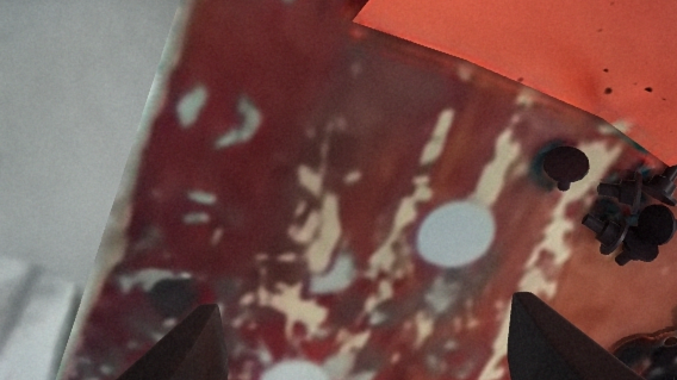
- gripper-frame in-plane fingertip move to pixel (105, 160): 12 cm to the left, then 8 cm down
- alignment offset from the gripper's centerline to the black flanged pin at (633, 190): 9 cm to the right, then 4 cm down
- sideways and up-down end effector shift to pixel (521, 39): 4 cm to the right, then 2 cm up
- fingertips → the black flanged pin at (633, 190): 14 cm
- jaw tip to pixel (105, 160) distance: 25 cm
